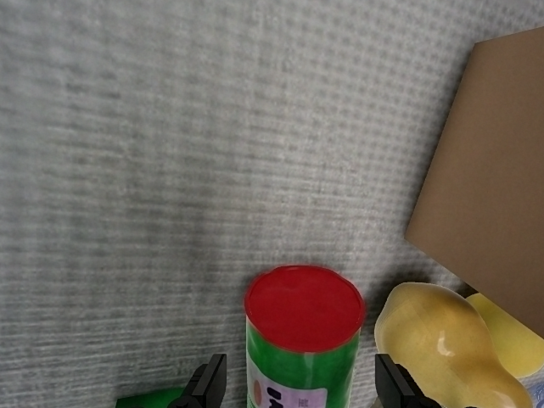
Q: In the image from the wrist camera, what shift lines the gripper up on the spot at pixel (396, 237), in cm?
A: right by 7.4cm; up by 7.1cm
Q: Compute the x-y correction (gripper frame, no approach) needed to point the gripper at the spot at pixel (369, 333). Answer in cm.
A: right by 6.1cm; down by 1.5cm
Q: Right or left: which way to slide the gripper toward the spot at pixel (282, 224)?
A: left
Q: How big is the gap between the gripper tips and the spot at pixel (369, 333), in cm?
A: 9.4cm
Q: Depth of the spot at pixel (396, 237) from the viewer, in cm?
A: 20.7cm
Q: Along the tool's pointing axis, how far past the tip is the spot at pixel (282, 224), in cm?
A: 0.7cm
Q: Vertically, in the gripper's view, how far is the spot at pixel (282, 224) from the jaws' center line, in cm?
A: up by 8.3cm
